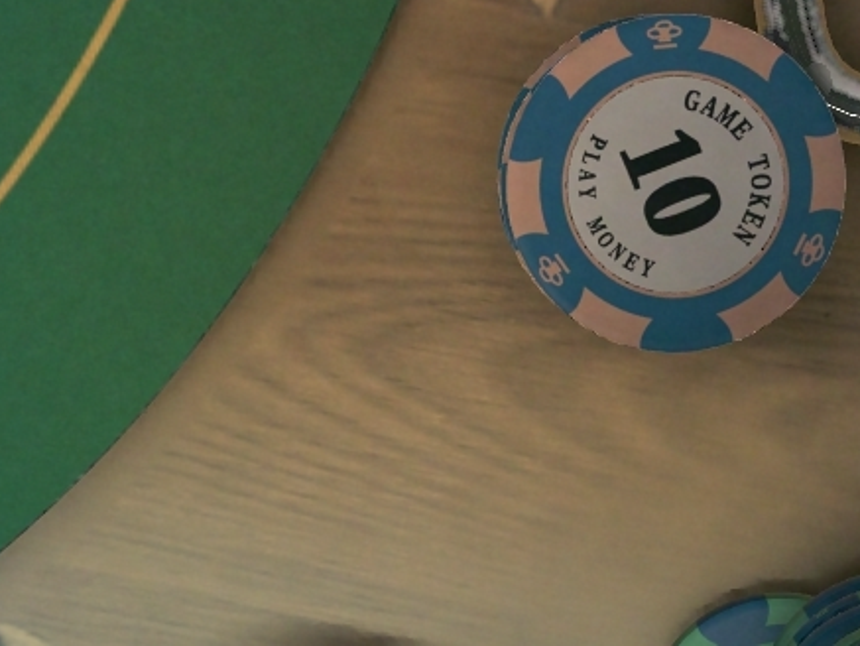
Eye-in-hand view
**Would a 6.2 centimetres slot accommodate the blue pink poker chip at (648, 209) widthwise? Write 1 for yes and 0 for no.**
1

